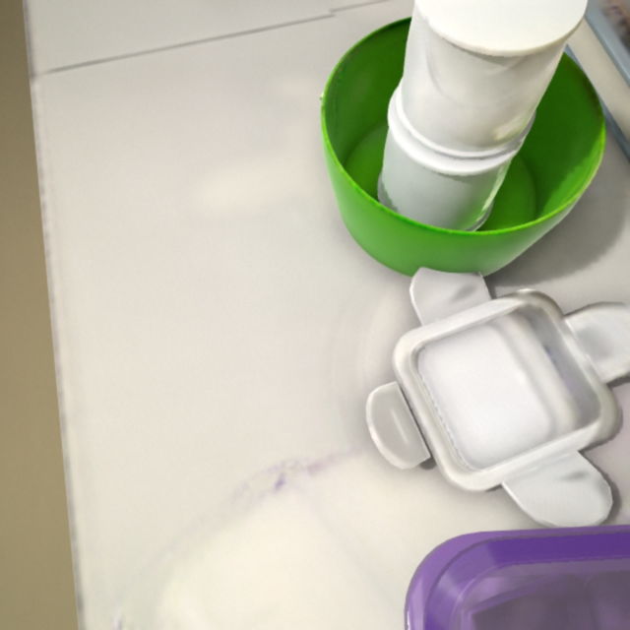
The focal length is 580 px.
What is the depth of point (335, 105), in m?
0.22
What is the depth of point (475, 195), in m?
0.21
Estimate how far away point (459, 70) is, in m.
0.16
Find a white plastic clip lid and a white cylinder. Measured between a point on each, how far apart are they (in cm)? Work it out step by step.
White plastic clip lid: at (495, 363), depth ~ 21.5 cm
White cylinder: at (432, 182), depth ~ 20.3 cm
Offset across the image ~ 7.0 cm
Depth offset = 21.5 - 20.3 = 1.2 cm
Total distance = sqrt(offset across the image**2 + depth offset**2) = sqrt(7.0**2 + 1.2**2) = 7.1 cm
